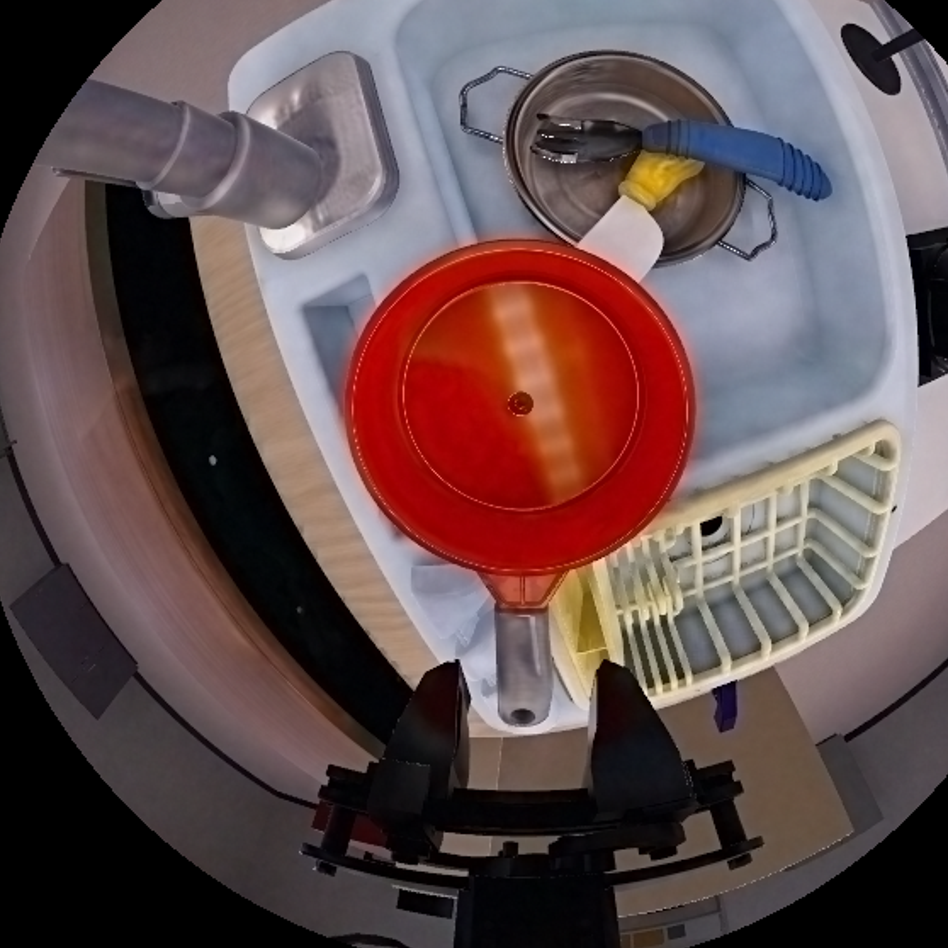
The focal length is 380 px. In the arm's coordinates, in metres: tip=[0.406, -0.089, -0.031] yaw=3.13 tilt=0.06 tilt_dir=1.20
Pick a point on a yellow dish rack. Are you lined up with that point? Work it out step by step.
Yellow dish rack: at (588, 605)
Spot straight below the gripper: (532, 651)
Offset right in the image ≈ 0.028 m
Offset up in the image ≈ -0.037 m (as if seen from straight overhead; perspective puts the point's pixel above the landing spot)
Image right, in the arm's axes = (cos(yaw), sin(yaw)) = (cos(3.13), sin(3.13)) = (-1.000, 0.012)
Image up, in the arm's axes = (-sin(yaw), cos(yaw)) = (-0.012, -1.000)
Move = offset right * image right + offset up * image up = 0.028 * (-1.000, 0.012) + (-0.037) * (-0.012, -1.000) = (-0.028, 0.037) m
Goal = tip + move = (0.406, -0.089) + (-0.028, 0.037) = (0.378, -0.052) m
Distance to move = sqrt((-0.028)^2 + 0.037^2) = 0.046 m
Lined up (within 0.02 m)? 0.046 >= 0.02, so no
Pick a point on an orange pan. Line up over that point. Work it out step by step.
Orange pan: at (510, 391)
Spot straight below the gripper: (532, 651)
Offset right in the image ≈ -0.008 m
Offset up in the image ≈ 0.078 m
Image right, in the arm's axes = (cos(yaw), sin(yaw)) = (cos(3.13), sin(3.13)) = (-1.000, 0.012)
Image up, in the arm's axes = (-sin(yaw), cos(yaw)) = (-0.012, -1.000)
Move = offset right * image right + offset up * image up = -0.008 * (-1.000, 0.012) + 0.078 * (-0.012, -1.000) = (0.007, -0.078) m
Goal = tip + move = (0.406, -0.089) + (0.007, -0.078) = (0.413, -0.167) m
Distance to move = sqrt(0.007^2 + (-0.078)^2) = 0.078 m
Lined up before the move (within 0.02 m)? 0.078 >= 0.02, so no
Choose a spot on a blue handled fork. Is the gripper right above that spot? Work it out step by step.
Blue handled fork: at (746, 143)
Spot straight below the gripper: (532, 651)
Offset right in the image ≈ 0.082 m
Offset up in the image ≈ 0.175 m
Image right, in the arm's axes = (cos(yaw), sin(yaw)) = (cos(3.13), sin(3.13)) = (-1.000, 0.012)
Image up, in the arm's axes = (-sin(yaw), cos(yaw)) = (-0.012, -1.000)
Move = offset right * image right + offset up * image up = 0.082 * (-1.000, 0.012) + 0.175 * (-0.012, -1.000) = (-0.084, -0.174) m
Goal = tip + move = (0.406, -0.089) + (-0.084, -0.174) = (0.322, -0.263) m
Distance to move = sqrt((-0.084)^2 + (-0.174)^2) = 0.193 m
Lined up (within 0.02 m)? 0.193 >= 0.02, so no
